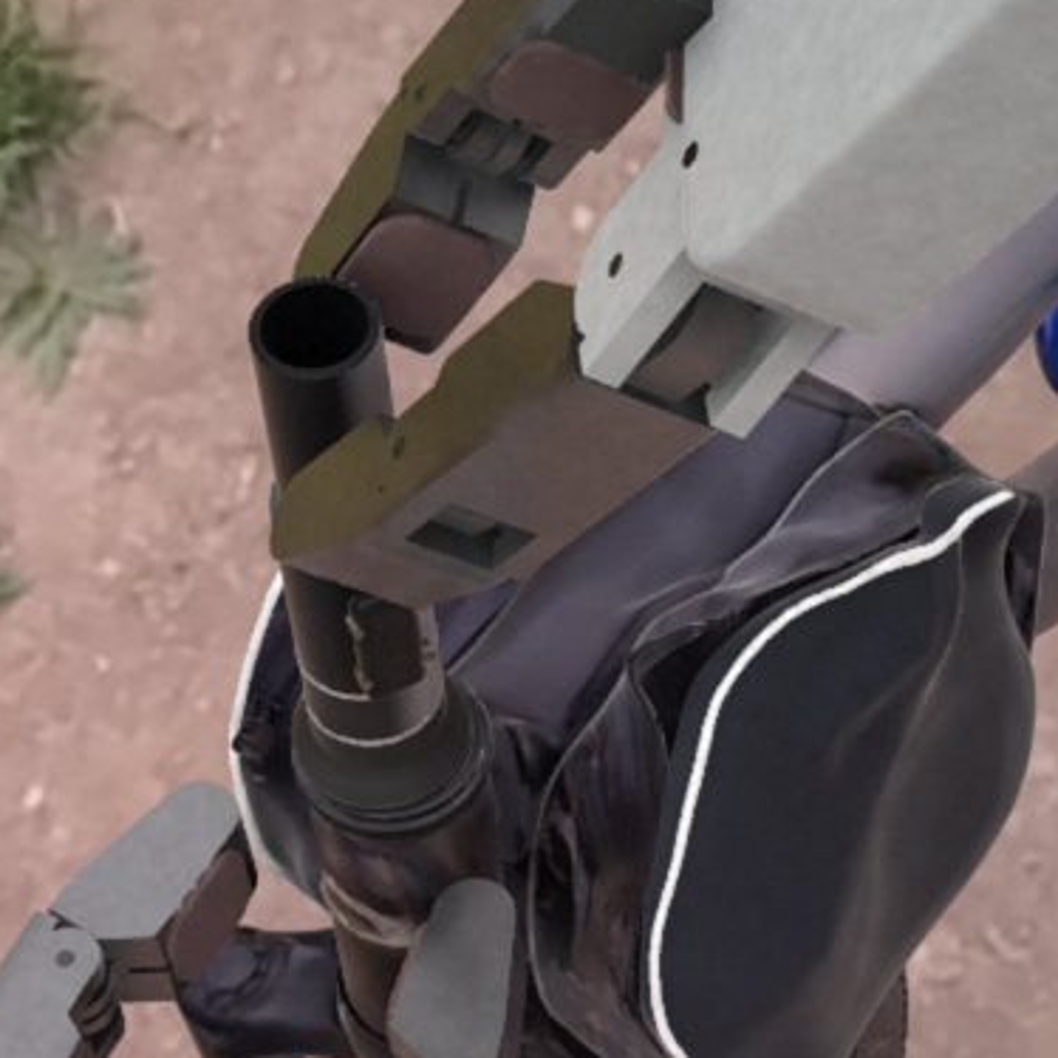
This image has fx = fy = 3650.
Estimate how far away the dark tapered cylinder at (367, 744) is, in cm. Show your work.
Real span: about 4.4 cm
Opposite edges: (297, 756), (471, 727)
Span in pixels = sqrt((471 - 297)^2 + (756 - 727)^2) = 176 px
Depth = focal length * real span / span in pixels = 3650 * 4.4 / 176 = 91.3 cm
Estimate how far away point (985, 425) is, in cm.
184.8
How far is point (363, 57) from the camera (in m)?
2.041
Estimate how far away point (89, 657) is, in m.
1.958
